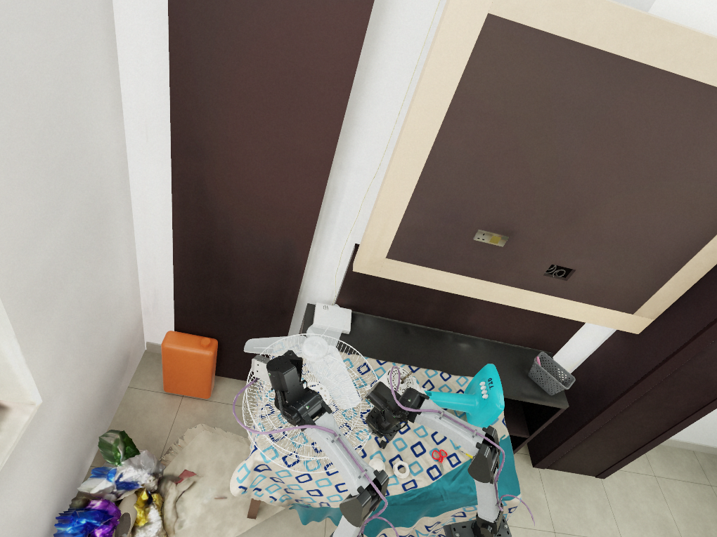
the grey plastic basket at x=549, y=387 observed depth - 207 cm
distance camera to the translucent white fan blade at x=323, y=344 - 131 cm
the point at x=198, y=370 vs the point at x=692, y=91 closest - The point at x=692, y=91
Distance (the point at x=171, y=392, the grey plastic basket at x=549, y=387) - 184 cm
the point at x=259, y=474 depth estimate - 150 cm
depth reading for the point at x=637, y=411 - 213 cm
line length the translucent white fan blade at x=323, y=344 to the point at x=654, y=408 - 174 cm
the point at x=171, y=392/the point at x=284, y=115 farther from lens - The point at x=171, y=392
